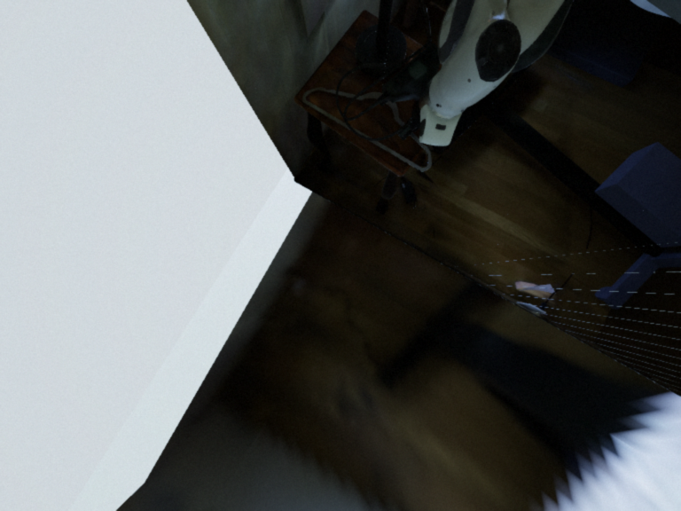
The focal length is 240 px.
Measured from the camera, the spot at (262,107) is 757 mm away.
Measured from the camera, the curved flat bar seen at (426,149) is 673 mm away.
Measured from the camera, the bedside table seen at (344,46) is 749 mm away.
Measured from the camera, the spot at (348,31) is 752 mm away.
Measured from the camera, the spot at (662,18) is 1164 mm away.
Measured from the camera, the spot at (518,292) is 1138 mm away.
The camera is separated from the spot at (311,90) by 734 mm.
